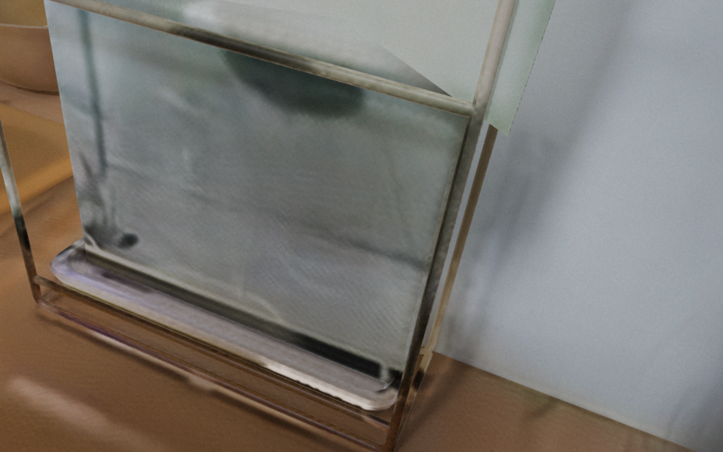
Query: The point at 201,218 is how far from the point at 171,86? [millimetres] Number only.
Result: 69
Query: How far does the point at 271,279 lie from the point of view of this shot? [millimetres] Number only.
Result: 302
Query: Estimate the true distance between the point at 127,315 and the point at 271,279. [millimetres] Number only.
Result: 86
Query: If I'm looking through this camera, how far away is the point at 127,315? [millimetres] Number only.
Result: 321
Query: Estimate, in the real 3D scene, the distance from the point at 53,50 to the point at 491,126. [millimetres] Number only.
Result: 209
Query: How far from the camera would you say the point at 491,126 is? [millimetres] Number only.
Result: 270
